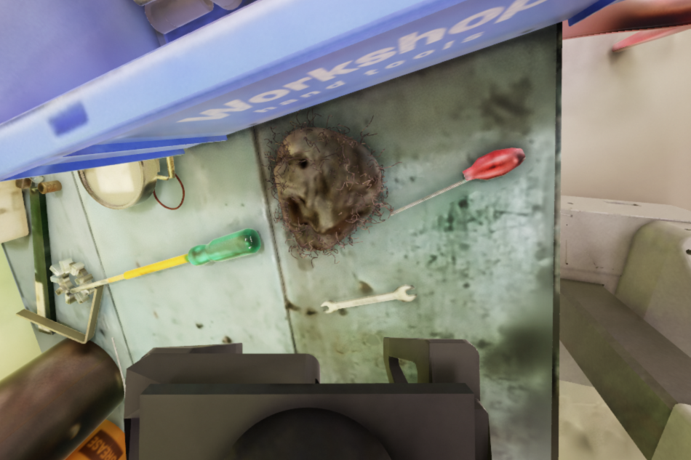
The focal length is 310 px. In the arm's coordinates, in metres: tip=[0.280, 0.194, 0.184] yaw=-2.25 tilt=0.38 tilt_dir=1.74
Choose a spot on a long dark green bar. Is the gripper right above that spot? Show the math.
Long dark green bar: at (47, 308)
Spot straight below the gripper: (342, 276)
Gap right in the image ≈ -0.385 m
Gap up in the image ≈ -0.093 m
Image right, in the arm's axes = (cos(yaw), sin(yaw)) = (cos(-2.25), sin(-2.25)) = (-0.628, -0.778)
Image up, in the arm's axes = (-sin(yaw), cos(yaw)) = (0.778, -0.628)
Move = gap right × image right + gap up × image up = -0.385 × (-0.628, -0.778) + (-0.093) × (0.778, -0.628) = (0.169, 0.358) m
Goal = tip + move = (0.280, 0.194) + (0.169, 0.358) = (0.449, 0.552) m
Distance to move = √(0.169² + 0.358²) = 0.396 m
Lined up (within 0.02 m)? 0.396 ≥ 0.02, so no
